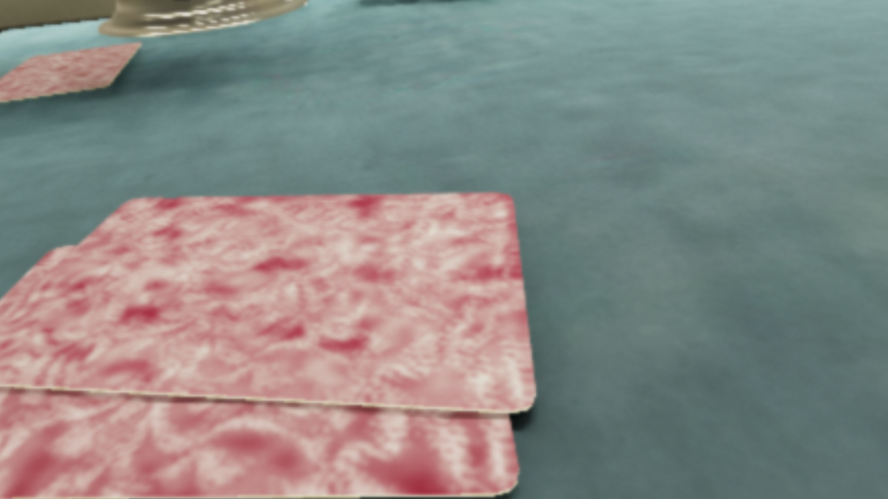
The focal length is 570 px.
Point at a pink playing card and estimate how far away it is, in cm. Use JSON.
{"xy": [367, 291], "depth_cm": 9.2}
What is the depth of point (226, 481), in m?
0.066
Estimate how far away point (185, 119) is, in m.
0.189
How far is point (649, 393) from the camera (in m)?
0.073
